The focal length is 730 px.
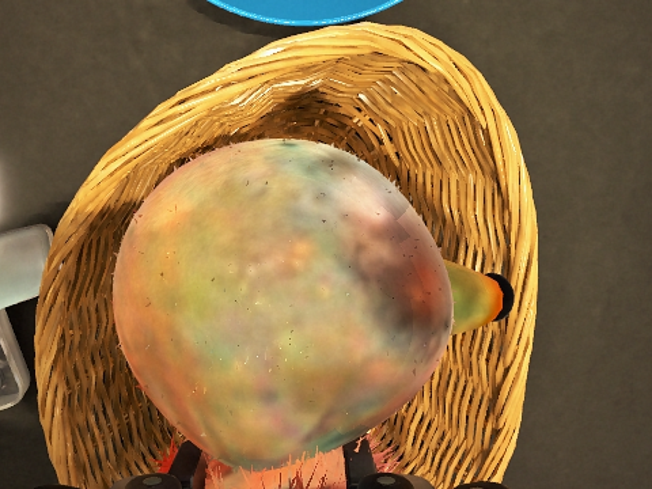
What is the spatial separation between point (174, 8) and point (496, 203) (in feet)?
0.420

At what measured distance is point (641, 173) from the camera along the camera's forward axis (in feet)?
0.918

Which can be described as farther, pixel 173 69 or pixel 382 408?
pixel 173 69

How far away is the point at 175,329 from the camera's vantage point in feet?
0.520

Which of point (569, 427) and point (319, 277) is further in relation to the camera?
point (569, 427)

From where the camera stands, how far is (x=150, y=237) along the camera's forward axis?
6.53 inches

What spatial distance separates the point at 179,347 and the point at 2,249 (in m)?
0.140

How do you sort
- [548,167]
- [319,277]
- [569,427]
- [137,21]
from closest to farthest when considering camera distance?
[319,277] → [137,21] → [548,167] → [569,427]

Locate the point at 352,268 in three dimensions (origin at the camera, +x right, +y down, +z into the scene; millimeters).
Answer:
(6, 5, 156)

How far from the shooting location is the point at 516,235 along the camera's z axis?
0.735 ft

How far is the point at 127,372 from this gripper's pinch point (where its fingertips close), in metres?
0.097

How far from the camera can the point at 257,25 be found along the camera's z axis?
254mm

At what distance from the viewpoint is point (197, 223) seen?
0.159 meters

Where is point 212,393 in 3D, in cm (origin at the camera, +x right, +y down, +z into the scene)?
(-2.5, 3.3, 15.9)

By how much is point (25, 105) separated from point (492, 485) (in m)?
0.206

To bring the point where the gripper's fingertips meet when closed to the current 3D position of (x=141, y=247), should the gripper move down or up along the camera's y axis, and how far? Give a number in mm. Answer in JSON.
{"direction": "up", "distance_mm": 58}

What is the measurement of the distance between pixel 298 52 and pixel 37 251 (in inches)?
5.23

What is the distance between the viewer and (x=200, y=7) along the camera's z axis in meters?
0.251

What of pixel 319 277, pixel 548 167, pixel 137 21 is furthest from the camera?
pixel 548 167

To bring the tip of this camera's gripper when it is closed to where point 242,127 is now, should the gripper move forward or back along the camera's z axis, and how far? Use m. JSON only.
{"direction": "forward", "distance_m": 0.068}

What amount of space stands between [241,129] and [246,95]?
5.0cm

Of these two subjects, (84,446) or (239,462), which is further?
(84,446)

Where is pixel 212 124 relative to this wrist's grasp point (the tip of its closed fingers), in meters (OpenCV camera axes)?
(-0.024, -0.099, 0.038)

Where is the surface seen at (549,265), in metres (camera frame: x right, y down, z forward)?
(0.089, 0.008, 0.292)

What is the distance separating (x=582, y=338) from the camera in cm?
30.4

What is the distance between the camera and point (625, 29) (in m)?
0.261

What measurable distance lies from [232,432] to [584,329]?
0.622 ft
